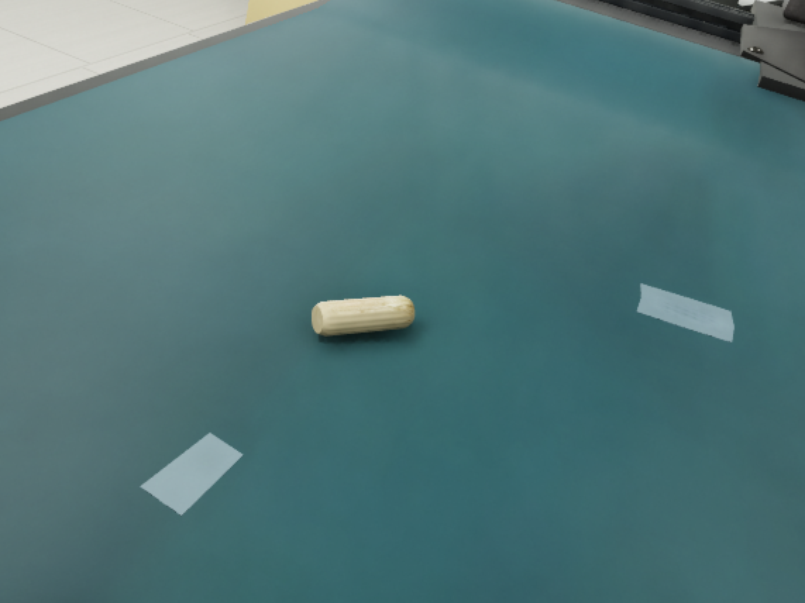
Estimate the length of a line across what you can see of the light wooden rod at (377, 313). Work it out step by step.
True size ≈ 2.5 cm
Opposite edges: (311, 320), (414, 310)
Size in pixels = √((414 - 311)² + (320 - 310)²) = 103 px
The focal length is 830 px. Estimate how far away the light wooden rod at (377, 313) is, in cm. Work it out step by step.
Depth = focal length · true size / size in pixels = 830 · 2.5 / 103 = 20.1 cm
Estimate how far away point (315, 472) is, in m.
0.158
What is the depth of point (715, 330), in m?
0.236
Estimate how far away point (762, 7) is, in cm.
62.7
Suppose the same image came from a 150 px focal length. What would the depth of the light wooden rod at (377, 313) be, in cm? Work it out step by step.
Depth = focal length · true size / size in pixels = 150 · 2.5 / 103 = 3.6 cm
